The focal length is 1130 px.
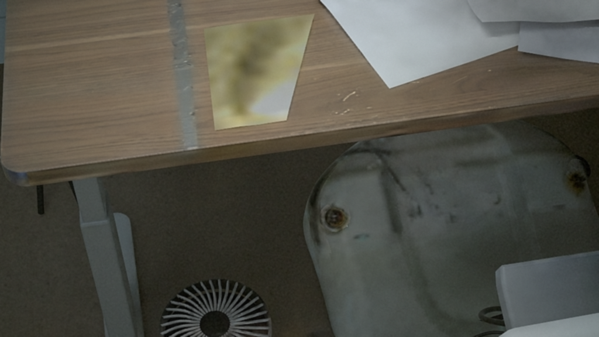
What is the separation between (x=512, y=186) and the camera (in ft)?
7.388

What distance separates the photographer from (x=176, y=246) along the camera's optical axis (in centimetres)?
232.6

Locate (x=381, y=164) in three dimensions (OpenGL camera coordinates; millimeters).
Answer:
(160, 7, -2219)

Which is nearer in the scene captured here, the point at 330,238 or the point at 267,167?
the point at 330,238

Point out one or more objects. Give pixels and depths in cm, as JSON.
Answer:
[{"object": "gold foil paper", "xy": [240, 91], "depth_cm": 134.6}]

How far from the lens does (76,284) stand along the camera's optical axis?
226.4cm

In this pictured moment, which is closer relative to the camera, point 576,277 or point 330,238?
point 576,277

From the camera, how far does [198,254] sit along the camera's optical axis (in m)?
2.308

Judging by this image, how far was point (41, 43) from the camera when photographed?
4.685 ft

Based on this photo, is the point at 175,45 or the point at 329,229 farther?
the point at 329,229

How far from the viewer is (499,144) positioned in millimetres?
2266

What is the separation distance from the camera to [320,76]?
1.367 m

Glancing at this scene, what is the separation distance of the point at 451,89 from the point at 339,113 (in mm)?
139

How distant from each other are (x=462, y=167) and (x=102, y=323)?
30.44 inches

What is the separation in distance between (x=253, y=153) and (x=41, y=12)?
37.5cm

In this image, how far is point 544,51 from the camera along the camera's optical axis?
54.29 inches

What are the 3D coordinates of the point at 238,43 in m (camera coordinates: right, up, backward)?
(-0.076, 0.155, -1.408)

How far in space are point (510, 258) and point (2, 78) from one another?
128.7 centimetres
